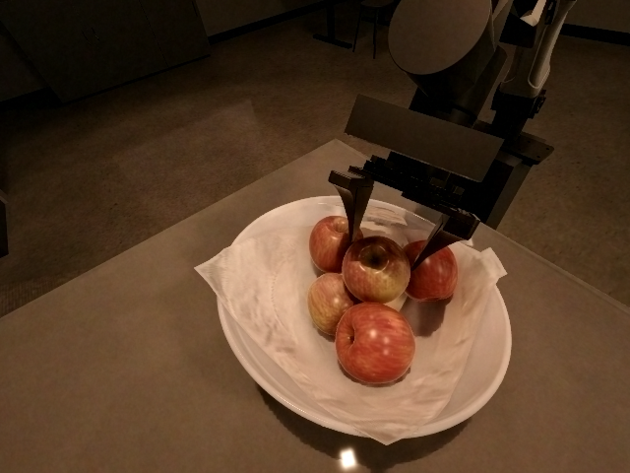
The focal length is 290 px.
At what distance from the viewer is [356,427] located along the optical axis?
21.6cm

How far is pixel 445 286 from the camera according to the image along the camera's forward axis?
1.128 ft

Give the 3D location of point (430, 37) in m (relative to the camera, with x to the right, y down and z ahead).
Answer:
(0.068, -0.117, 0.173)

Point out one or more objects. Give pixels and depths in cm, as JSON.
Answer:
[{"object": "white bowl", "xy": [494, 324], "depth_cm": 31.7}, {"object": "red apple", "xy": [387, 346], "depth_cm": 28.5}]

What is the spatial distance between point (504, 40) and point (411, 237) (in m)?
0.254

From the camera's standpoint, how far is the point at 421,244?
14.22 inches

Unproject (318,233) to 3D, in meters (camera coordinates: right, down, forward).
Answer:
(0.004, -0.004, 0.380)

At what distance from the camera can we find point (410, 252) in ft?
1.187

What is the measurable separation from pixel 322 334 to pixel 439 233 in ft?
0.713

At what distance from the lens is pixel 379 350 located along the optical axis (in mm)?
283

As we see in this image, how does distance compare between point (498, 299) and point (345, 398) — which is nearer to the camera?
point (345, 398)

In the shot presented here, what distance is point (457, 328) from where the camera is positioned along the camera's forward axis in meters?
0.348

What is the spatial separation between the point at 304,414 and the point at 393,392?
0.388 ft

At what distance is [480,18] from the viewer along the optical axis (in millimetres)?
159

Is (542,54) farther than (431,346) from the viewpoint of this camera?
Yes

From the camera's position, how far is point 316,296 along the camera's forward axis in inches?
14.46

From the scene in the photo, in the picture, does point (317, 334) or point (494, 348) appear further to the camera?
point (317, 334)

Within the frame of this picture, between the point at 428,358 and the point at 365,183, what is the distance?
215 millimetres
